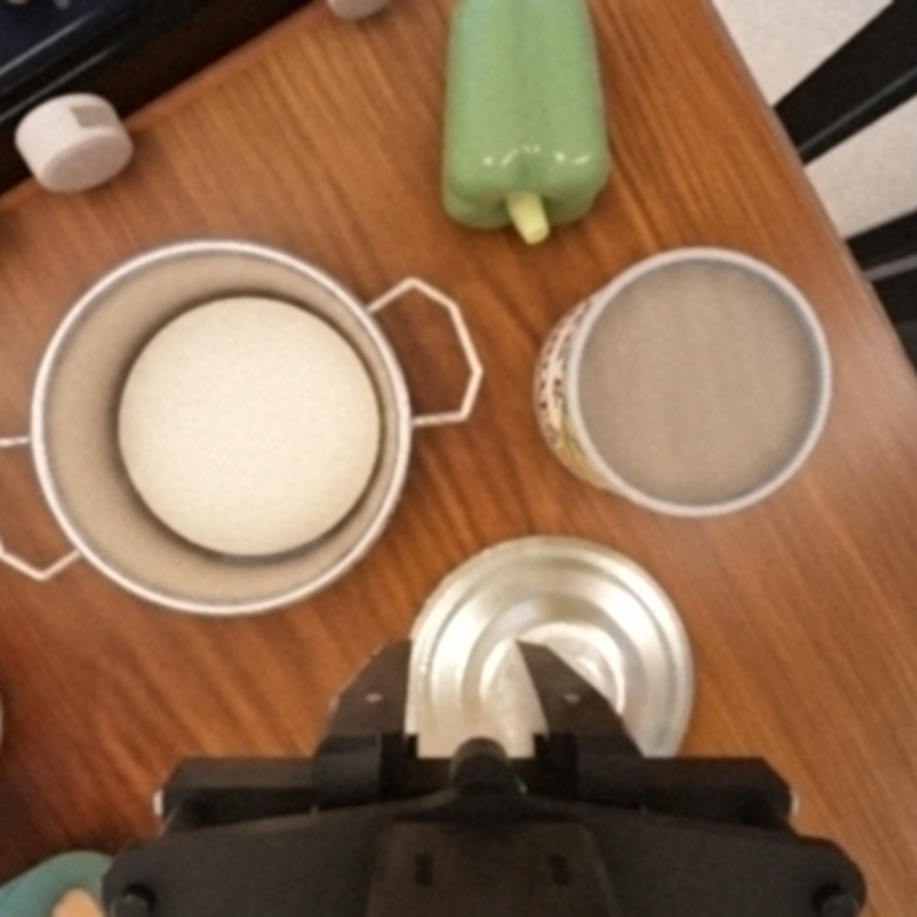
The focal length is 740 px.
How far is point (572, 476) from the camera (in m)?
0.231
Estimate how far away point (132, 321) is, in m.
0.212
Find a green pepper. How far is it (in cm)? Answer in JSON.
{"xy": [537, 58], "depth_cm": 18.7}
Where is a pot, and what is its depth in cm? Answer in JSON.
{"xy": [293, 432], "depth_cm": 22.6}
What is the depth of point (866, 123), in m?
0.661
